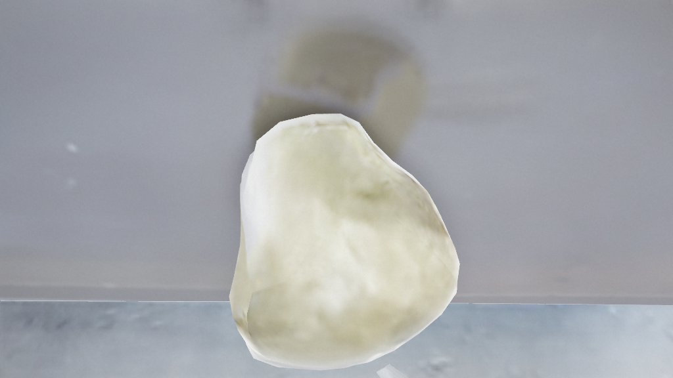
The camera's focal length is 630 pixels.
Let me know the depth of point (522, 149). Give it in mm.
160 mm.
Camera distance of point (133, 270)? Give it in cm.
19.7 cm.
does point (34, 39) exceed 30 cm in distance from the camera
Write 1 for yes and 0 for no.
0
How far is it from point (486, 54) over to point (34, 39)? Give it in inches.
3.9 in.
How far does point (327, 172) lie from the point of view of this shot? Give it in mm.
131 mm.
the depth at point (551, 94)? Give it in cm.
14.8 cm.
